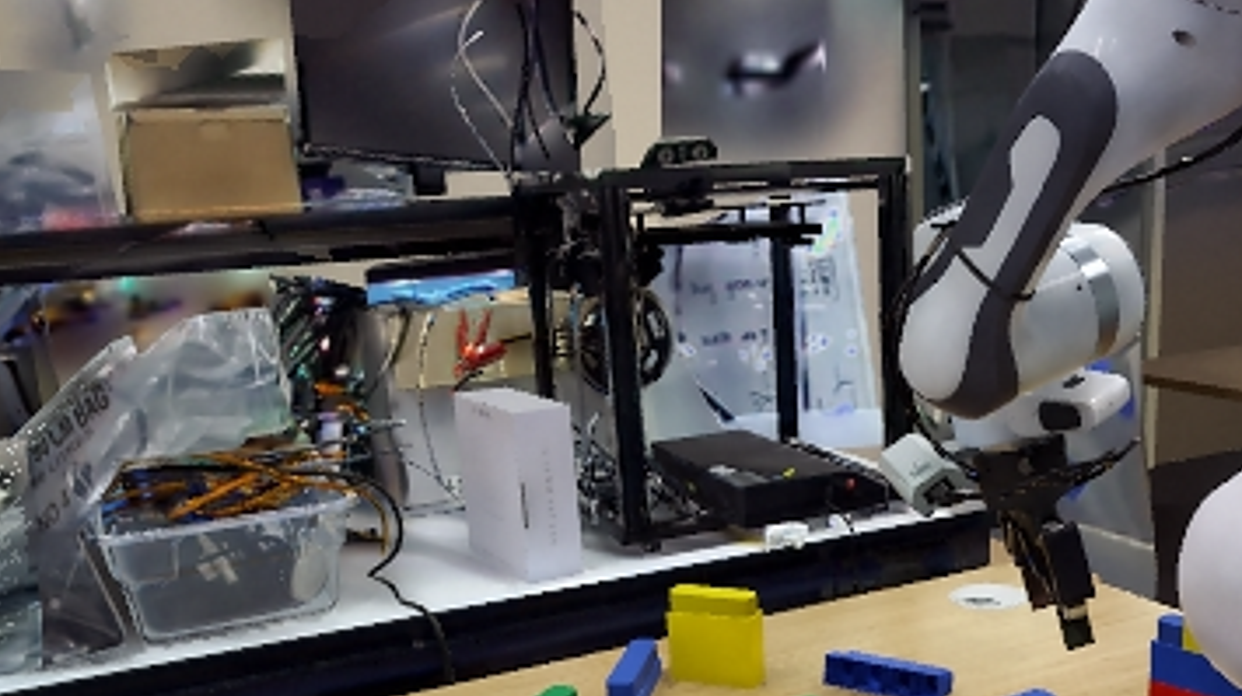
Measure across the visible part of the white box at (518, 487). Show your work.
Actual span ≈ 25.2 cm
Edges: (510, 388), (527, 583)
Span in pixels = √((527 − 510)² + (583 − 388)²) = 196 px
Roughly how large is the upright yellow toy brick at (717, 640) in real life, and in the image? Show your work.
Actual span ≈ 10.3 cm
Edges: (717, 588), (717, 685)
Span in pixels = 685 − 588 = 97 px
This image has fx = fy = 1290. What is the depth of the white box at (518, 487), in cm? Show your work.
Distance = focal length × actual span / span in pixels = 1290 × 25.2 / 196 = 165.9 cm
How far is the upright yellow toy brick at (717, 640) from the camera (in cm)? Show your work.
Distance = focal length × actual span / span in pixels = 1290 × 10.3 / 97 = 137.0 cm
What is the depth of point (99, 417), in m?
1.412
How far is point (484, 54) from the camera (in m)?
2.006
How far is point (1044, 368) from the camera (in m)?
0.840
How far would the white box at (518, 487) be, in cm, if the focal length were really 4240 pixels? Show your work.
Distance = focal length × actual span / span in pixels = 4240 × 25.2 / 196 = 545.1 cm
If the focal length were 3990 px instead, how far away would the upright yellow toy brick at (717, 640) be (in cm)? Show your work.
Distance = focal length × actual span / span in pixels = 3990 × 10.3 / 97 = 423.7 cm
